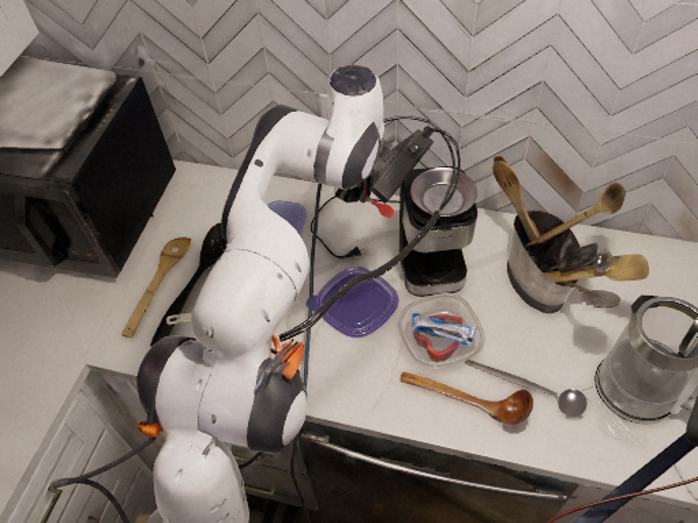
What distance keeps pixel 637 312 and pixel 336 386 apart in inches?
23.79

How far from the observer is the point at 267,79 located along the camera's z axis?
4.815 feet

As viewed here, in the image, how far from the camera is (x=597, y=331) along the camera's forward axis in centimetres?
139.2

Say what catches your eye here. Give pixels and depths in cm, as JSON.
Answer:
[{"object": "metal utensil", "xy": [573, 407], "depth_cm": 128.7}, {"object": "black microwave", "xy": [119, 143], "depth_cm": 142.9}, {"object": "light wooden utensil", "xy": [168, 258], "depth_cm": 156.2}, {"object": "pale wooden turner", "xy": [635, 268], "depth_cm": 121.4}, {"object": "glass kettle", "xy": [655, 353], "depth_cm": 110.5}]

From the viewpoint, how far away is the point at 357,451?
1425mm

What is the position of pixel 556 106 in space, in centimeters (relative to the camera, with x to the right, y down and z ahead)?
(43.1, -32.1, 132.4)

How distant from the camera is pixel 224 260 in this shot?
2.553 ft

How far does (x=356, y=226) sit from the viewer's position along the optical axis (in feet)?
5.263

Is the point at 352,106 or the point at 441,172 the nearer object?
the point at 352,106

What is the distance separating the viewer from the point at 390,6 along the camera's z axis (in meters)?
1.240

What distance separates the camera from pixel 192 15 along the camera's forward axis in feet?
4.527

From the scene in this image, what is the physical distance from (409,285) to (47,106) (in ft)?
2.902

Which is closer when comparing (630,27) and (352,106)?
(352,106)

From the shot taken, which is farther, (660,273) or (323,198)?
(323,198)

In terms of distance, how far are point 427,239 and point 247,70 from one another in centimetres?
58.1

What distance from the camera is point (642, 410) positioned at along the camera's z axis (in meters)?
1.226

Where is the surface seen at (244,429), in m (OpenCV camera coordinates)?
(-0.122, 0.197, 0.749)

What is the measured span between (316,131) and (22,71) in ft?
2.990
